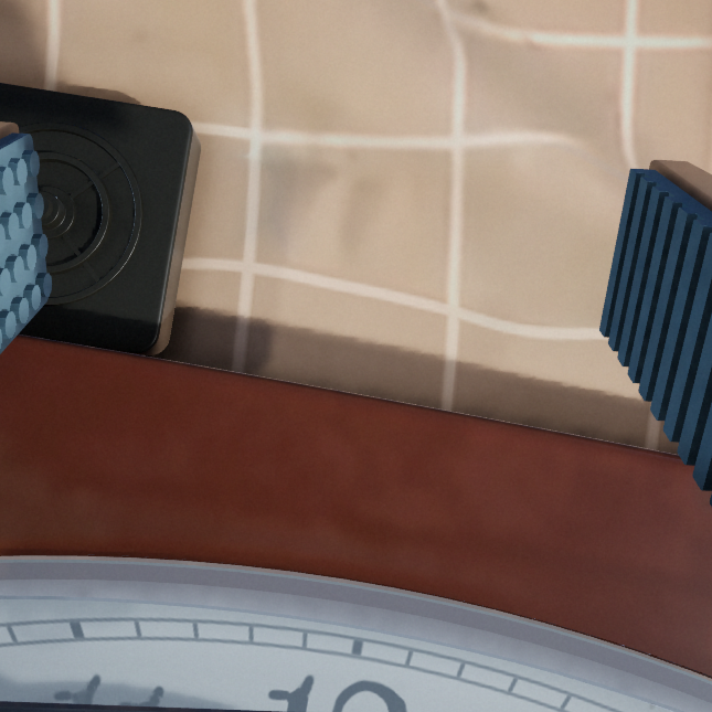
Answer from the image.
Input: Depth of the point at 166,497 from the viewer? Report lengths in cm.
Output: 16.5cm.
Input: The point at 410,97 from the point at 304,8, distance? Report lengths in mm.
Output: 34mm.
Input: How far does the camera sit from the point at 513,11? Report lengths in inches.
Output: 8.1in.
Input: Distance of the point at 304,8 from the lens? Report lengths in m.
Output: 0.198m.
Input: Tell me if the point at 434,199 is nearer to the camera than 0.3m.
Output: Yes.
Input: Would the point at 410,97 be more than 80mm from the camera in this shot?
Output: Yes.
